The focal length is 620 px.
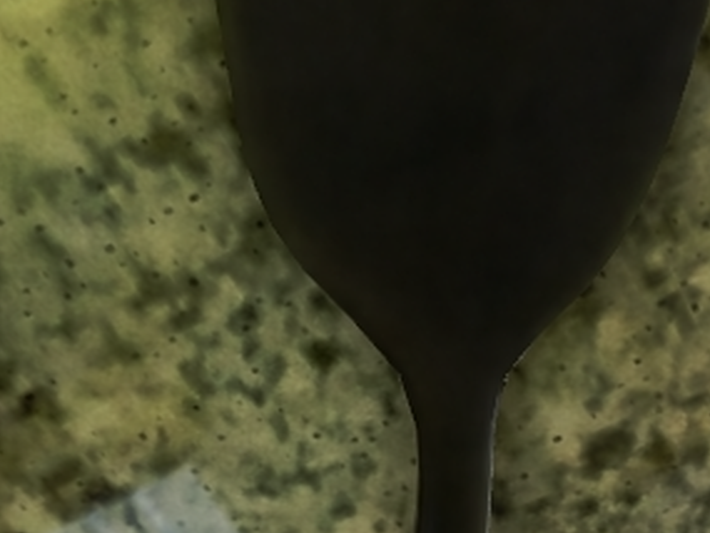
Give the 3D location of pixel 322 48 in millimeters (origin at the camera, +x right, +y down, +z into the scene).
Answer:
(-6, -45, 120)

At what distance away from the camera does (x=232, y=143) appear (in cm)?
14.5

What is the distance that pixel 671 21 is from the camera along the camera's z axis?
10.9 centimetres

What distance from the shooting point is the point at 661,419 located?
0.548 ft

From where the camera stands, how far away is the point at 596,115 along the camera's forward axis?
12.2 cm

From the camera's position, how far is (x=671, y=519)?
180mm

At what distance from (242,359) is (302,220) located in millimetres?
48

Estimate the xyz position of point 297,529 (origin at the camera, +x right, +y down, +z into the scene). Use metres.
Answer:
(-0.014, 0.070, 0.191)

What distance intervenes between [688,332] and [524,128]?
74 millimetres

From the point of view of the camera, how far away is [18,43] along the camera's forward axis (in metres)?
0.14

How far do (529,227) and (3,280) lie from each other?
0.13 metres

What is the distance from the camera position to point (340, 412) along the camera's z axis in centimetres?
17.4

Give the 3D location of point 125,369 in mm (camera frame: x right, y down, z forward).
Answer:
(-58, 24, 174)

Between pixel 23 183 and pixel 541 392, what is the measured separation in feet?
0.46

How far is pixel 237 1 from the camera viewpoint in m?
0.12

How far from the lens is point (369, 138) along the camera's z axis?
13.0cm

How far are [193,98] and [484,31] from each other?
0.07 m

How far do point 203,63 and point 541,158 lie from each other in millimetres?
79
